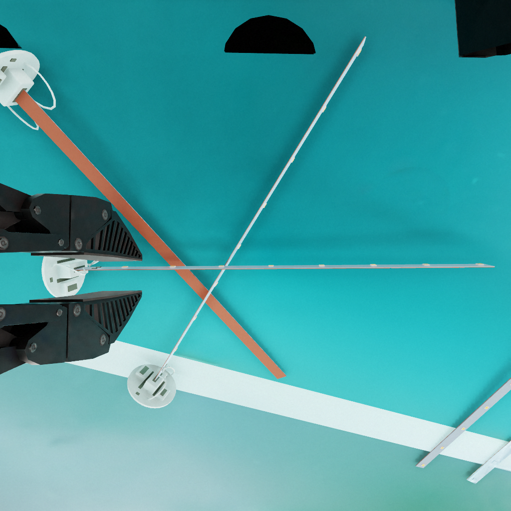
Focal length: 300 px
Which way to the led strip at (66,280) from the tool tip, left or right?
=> left
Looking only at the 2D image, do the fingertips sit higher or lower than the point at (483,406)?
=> higher
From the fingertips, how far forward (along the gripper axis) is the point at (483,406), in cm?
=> 8.8
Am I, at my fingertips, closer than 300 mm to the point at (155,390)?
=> yes
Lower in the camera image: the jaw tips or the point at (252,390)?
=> the point at (252,390)
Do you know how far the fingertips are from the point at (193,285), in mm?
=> 52
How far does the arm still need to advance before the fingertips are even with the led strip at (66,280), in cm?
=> 1.0
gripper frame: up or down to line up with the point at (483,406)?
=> down
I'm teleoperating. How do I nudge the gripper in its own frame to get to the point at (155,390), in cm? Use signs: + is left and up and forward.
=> (-0.6, -9.6, 5.5)
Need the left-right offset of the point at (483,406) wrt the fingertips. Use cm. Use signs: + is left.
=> -30.1
